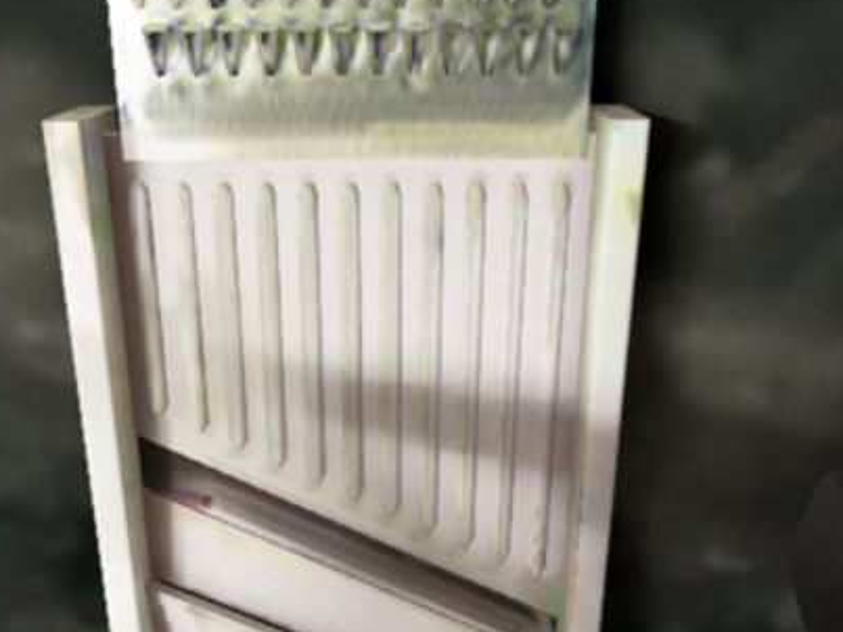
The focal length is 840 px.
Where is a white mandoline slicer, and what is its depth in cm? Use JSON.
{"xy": [314, 434], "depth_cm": 14.1}
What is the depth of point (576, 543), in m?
0.141
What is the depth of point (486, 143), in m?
0.123
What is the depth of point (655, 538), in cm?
16.2
